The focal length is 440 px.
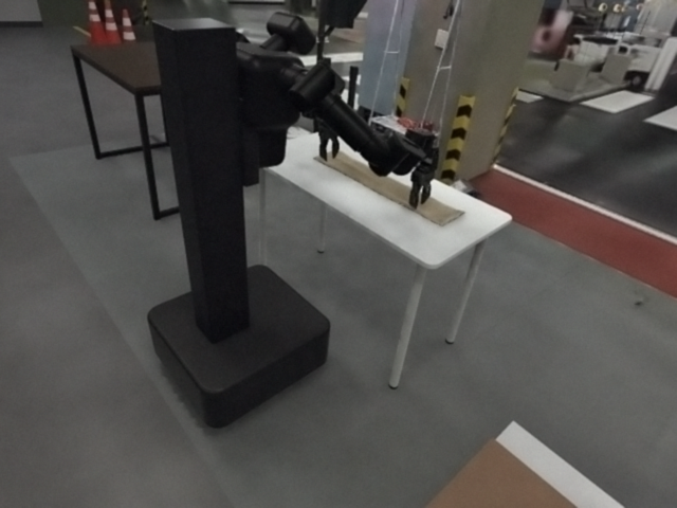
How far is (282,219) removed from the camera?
322.2cm

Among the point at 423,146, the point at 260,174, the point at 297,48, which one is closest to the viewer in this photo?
the point at 297,48

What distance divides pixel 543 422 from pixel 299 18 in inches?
74.98

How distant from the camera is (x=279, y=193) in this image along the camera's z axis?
3.562 metres

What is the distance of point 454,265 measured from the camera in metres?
2.945

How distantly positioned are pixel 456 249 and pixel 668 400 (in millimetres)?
1470

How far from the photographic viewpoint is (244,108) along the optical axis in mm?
1316

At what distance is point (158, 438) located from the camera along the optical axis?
1.739 metres

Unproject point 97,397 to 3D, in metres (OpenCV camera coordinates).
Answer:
(-1.018, 0.606, 1.865)

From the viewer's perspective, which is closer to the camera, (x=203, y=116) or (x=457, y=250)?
(x=203, y=116)

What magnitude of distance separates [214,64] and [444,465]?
5.447 feet

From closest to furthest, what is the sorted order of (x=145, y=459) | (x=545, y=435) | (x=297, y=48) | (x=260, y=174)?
(x=297, y=48) < (x=145, y=459) < (x=545, y=435) < (x=260, y=174)

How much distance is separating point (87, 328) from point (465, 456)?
1.858 meters

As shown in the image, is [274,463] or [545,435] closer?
[274,463]

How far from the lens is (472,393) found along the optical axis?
2.073 m

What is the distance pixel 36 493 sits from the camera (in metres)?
1.530

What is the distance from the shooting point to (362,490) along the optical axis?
5.403 feet

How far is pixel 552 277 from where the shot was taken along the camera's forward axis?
2.932m

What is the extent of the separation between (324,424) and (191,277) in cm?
82.3

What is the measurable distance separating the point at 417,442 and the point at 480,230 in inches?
36.02

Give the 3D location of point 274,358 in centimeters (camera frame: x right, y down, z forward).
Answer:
(-25.3, 41.2, 174.3)

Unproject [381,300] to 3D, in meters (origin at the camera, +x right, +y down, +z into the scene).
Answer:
(0.250, 0.269, 2.573)

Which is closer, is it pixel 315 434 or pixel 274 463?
pixel 274 463
